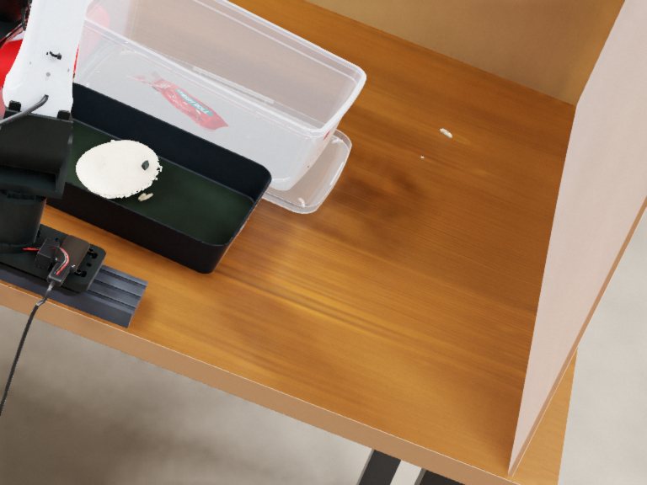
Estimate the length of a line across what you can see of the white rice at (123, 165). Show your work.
Physical size ≈ 8.7 cm
Edges: (84, 184), (154, 152)
Size in pixels = √((154 - 84)² + (184 - 152)²) = 77 px
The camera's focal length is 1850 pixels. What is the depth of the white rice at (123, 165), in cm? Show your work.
Distance = focal length · physical size / size in pixels = 1850 · 8.7 / 77 = 209.0 cm
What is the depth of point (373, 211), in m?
2.153
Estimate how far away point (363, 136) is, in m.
2.281
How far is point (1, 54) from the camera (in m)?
2.168
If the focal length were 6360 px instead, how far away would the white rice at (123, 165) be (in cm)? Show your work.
Distance = focal length · physical size / size in pixels = 6360 · 8.7 / 77 = 718.6 cm
